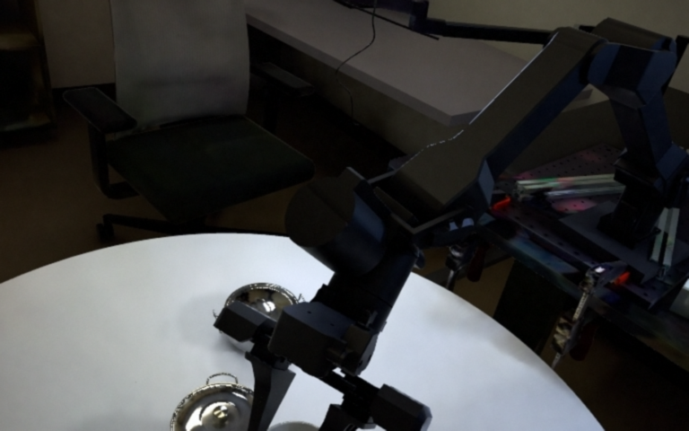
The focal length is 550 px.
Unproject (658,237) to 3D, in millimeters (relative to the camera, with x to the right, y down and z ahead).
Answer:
(458, 32, 804)

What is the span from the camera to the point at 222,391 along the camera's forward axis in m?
0.567

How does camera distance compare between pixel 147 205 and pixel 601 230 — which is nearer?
pixel 601 230

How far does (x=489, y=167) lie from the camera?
0.458m

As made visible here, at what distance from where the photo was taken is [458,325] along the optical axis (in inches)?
31.93

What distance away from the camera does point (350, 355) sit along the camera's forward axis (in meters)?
0.374

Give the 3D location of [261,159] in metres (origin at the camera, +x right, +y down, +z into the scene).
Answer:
(-0.244, -0.165, 1.620)

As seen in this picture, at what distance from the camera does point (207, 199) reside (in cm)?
142.9

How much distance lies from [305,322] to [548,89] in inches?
10.86

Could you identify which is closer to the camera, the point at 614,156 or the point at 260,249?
the point at 260,249

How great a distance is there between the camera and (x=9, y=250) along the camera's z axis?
1878mm

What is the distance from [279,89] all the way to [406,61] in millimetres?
450

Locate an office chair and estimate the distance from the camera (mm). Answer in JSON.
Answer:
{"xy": [158, 68], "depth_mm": 1555}

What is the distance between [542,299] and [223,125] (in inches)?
47.87

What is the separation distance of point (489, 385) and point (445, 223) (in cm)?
38.3

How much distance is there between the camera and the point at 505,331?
814mm

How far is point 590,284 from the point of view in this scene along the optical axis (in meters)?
0.694

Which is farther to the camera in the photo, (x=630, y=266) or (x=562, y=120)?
(x=562, y=120)
